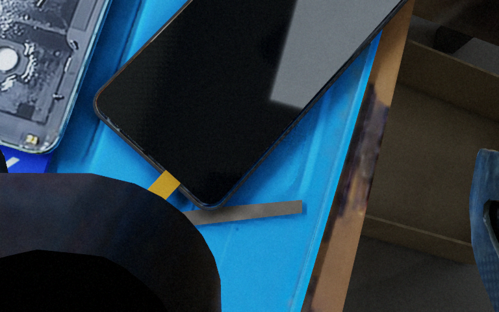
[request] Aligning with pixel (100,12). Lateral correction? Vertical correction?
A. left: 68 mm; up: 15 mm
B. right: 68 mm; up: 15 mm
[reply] A
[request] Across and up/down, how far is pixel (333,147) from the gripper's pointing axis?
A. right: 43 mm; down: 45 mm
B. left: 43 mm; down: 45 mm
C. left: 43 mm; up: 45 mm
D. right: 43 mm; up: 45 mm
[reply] A
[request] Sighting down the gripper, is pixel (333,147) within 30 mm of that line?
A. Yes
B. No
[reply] B
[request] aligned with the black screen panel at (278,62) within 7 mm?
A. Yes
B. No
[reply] B
